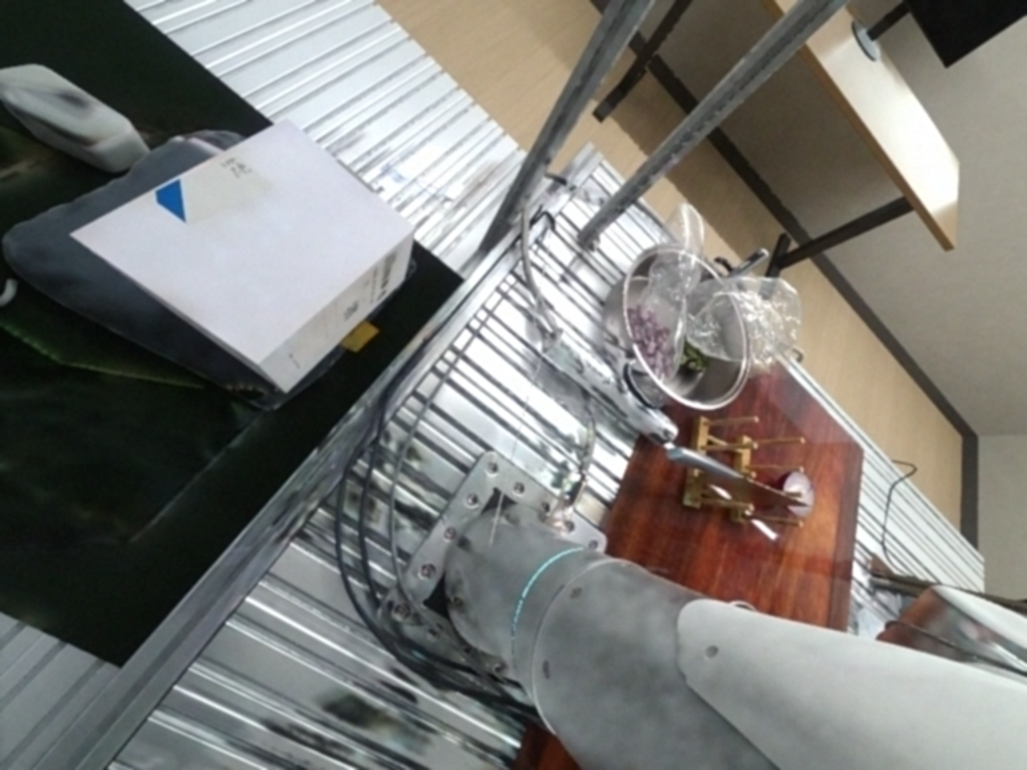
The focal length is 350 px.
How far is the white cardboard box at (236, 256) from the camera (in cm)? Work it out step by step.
Actual span ≈ 22.4 cm
Edges: (185, 321), (322, 148)
Span in the image = sqrt((322 - 185)^2 + (321 - 148)^2) = 221 px
Distance = focal length * actual span / span in the image = 350 * 22.4 / 221 = 35.5 cm
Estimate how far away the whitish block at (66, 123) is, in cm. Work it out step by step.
Actual span ≈ 8.0 cm
Edges: (52, 146), (86, 92)
Span in the image = sqrt((86 - 52)^2 + (146 - 92)^2) = 64 px
Distance = focal length * actual span / span in the image = 350 * 8.0 / 64 = 43.8 cm
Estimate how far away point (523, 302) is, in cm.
53.1
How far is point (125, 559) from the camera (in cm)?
38.2
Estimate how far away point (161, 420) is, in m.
0.415
